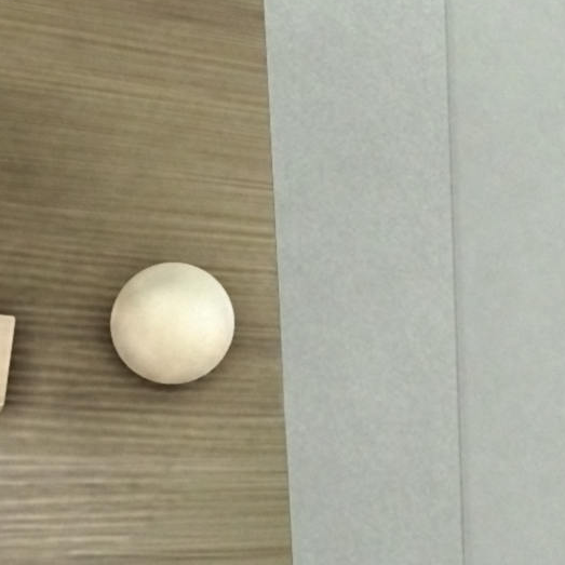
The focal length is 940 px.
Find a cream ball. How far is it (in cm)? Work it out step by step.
Position in the image: (149, 332)
Opposite edges: (110, 323), (234, 323)
Span in pixels = 234 − 110 = 124 px
Actual span ≈ 4.0 cm
Depth = focal length × actual span / span in pixels = 940 × 4.0 / 124 = 30.3 cm
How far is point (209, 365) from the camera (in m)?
0.31
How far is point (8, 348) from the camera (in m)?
0.30
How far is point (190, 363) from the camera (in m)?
0.30
